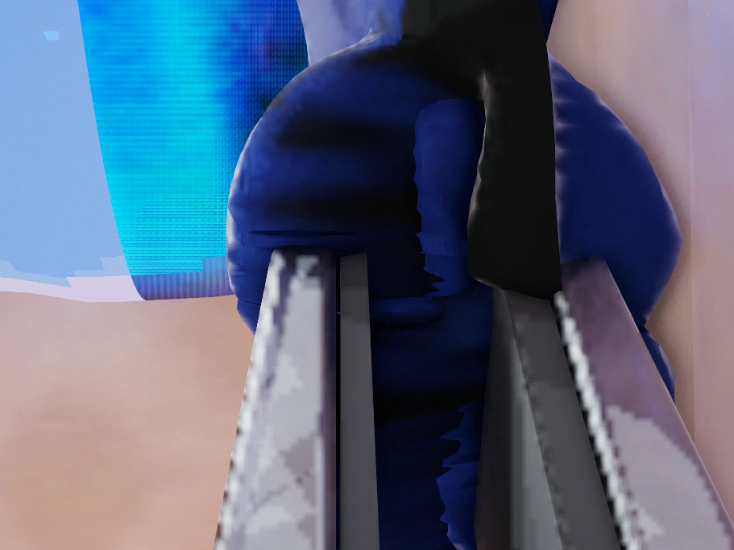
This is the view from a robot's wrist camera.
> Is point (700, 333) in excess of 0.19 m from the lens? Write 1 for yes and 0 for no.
0
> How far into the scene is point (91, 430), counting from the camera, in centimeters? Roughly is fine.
39 cm
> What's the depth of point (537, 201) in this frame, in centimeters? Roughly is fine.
9 cm
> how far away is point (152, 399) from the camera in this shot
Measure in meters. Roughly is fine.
0.39 m
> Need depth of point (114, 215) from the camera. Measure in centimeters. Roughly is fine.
19 cm
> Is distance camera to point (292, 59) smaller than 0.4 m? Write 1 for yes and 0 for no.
1
